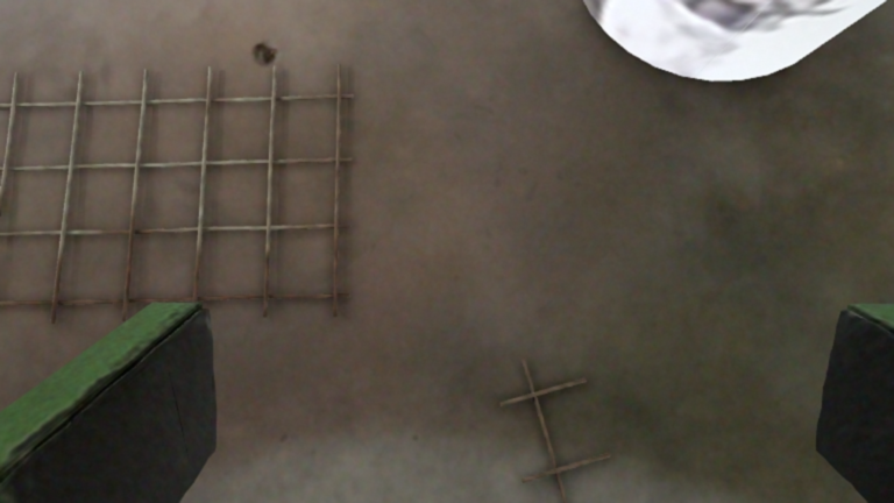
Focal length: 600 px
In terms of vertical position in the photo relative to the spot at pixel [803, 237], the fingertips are further down.
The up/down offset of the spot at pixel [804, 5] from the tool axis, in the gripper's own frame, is 9 centimetres up.
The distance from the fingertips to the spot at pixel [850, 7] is 43 centimetres.
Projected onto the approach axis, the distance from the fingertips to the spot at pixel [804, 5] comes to 32 centimetres.
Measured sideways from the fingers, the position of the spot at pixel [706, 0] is 16 centimetres to the right.
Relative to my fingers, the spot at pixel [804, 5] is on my right.
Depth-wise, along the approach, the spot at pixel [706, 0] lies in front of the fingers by 34 centimetres.
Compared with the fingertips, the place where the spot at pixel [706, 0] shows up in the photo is higher.
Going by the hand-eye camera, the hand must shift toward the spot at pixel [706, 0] up.
